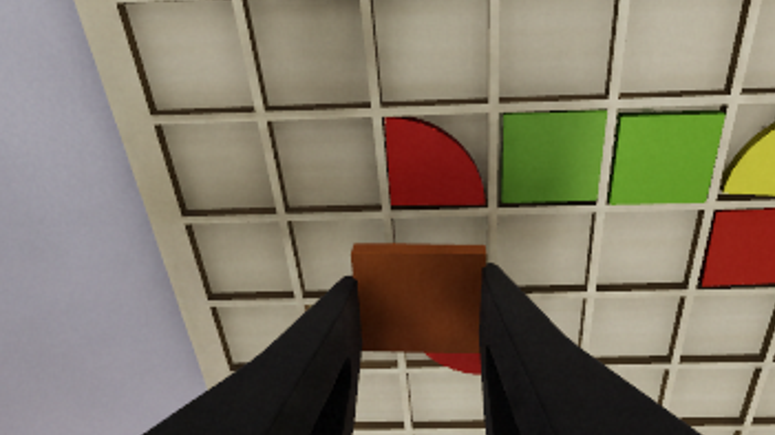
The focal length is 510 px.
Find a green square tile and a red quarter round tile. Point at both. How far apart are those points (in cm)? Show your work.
Green square tile: pixel (685, 146), depth ≈ 12.3 cm
Red quarter round tile: pixel (416, 151), depth ≈ 12.5 cm
Difference in the image plane ≈ 6.6 cm
Depth difference = 12.5 - 12.3 = 0.2 cm
Distance = sqrt(difference in the image plane^2 + depth difference^2) = sqrt(6.6^2 + 0.2^2) = 6.6 cm
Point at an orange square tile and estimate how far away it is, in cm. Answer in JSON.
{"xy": [394, 308], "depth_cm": 9.6}
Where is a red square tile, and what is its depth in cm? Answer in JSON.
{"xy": [731, 259], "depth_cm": 13.8}
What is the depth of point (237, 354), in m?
0.161
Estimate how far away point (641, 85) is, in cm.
12.0
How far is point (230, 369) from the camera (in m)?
0.161
